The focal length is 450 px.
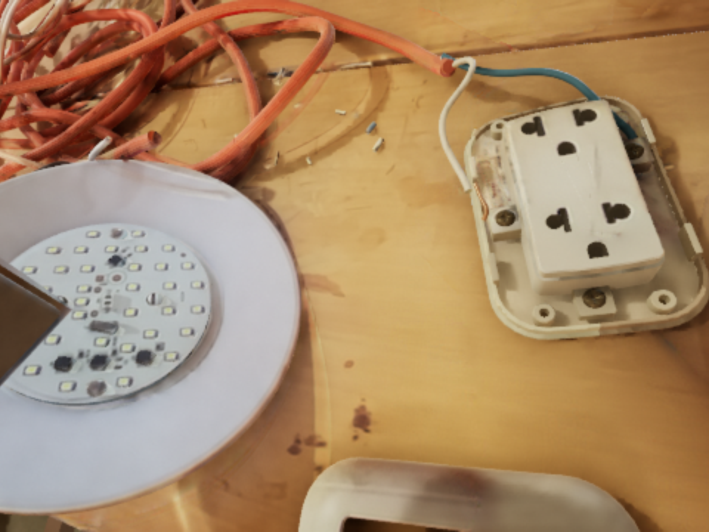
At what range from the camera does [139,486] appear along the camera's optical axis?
129 millimetres

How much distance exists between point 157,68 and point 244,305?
0.177m

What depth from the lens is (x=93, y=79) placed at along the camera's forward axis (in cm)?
30.1

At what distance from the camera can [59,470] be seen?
12.9 centimetres

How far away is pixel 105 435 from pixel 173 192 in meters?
0.113

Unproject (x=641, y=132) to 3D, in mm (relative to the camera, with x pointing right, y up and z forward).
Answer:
(104, 49, 172)

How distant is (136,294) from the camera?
17.6cm

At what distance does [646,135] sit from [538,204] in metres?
0.051

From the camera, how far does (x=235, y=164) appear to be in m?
0.222

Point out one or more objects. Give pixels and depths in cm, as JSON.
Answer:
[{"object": "white socket outlet", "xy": [591, 186], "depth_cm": 15.4}]

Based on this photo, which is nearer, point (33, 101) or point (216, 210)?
point (216, 210)

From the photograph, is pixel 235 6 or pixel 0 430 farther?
pixel 235 6

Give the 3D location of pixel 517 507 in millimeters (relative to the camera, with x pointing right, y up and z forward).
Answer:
(44, -66, 126)

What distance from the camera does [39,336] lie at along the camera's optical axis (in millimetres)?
88

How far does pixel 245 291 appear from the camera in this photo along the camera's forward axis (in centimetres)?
19.1

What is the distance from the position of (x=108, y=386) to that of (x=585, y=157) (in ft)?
0.600

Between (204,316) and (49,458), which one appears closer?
(49,458)

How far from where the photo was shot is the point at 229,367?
0.167 metres
